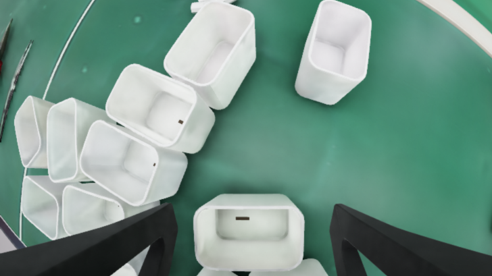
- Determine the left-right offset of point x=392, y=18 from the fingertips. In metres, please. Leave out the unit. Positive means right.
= +0.111
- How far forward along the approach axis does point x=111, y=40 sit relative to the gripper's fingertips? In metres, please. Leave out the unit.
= 0.092
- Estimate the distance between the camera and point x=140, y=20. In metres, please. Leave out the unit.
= 0.140
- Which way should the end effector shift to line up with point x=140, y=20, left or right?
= left
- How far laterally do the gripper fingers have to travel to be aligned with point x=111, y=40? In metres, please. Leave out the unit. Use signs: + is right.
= -0.116
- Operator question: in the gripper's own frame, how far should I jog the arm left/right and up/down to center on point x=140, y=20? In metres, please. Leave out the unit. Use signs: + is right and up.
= [-0.091, +0.100]
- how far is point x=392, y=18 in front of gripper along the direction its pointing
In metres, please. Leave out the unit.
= 0.101
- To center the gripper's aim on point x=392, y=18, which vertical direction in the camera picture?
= up
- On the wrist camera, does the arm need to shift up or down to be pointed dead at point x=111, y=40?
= up
